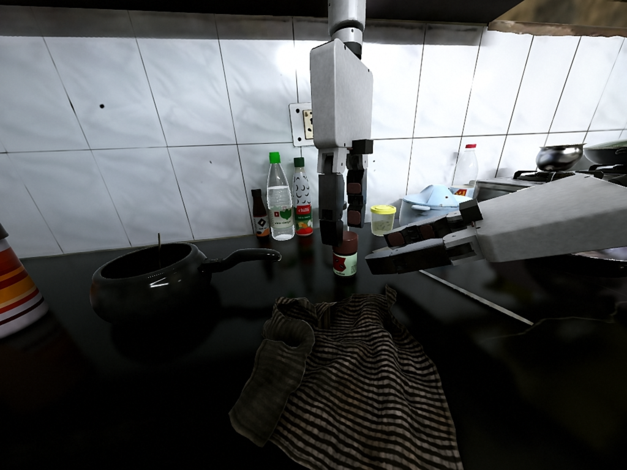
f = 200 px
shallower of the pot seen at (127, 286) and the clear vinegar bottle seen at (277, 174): The pot.
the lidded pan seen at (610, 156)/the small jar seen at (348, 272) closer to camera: The small jar.
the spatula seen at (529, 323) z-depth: 292 mm.
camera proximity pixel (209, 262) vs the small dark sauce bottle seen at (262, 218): Pixel (209, 262).
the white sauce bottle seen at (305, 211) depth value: 652 mm.
